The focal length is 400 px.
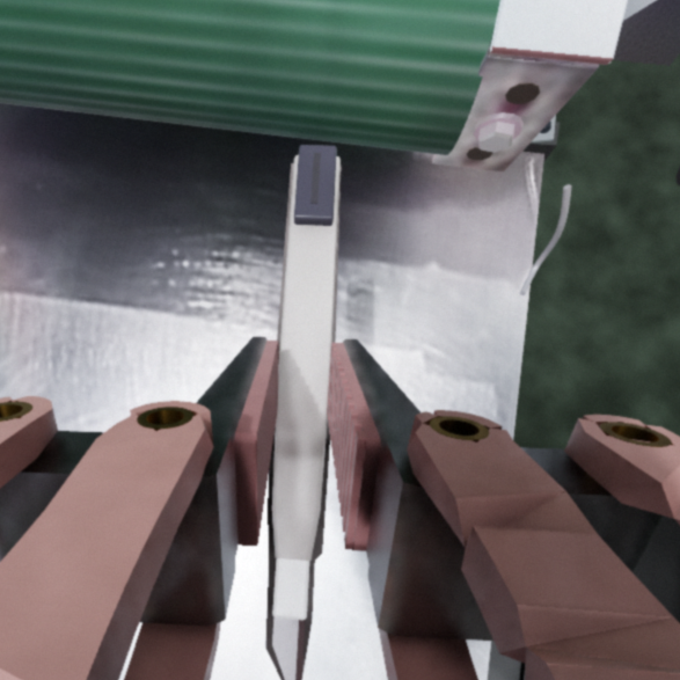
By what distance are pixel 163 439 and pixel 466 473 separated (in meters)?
0.028

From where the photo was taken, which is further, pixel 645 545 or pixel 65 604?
pixel 645 545

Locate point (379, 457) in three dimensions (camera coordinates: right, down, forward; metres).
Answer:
(0.005, 0.018, 0.053)

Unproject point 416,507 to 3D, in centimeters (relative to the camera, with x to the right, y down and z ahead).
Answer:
(0.8, 1.9, 4.0)

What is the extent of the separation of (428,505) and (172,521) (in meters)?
0.026

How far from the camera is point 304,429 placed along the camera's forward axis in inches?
4.08

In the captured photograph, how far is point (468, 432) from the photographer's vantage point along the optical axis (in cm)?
4.6

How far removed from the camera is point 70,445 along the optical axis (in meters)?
0.041

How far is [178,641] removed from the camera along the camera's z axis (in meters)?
0.039

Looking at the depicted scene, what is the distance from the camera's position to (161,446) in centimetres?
3.4

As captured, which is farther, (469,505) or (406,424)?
(406,424)

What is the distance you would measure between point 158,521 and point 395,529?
27mm

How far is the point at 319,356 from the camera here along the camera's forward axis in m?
0.115

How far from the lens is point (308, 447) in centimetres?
10.1

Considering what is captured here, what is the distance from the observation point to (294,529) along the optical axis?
0.091m

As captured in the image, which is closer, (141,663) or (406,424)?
(141,663)
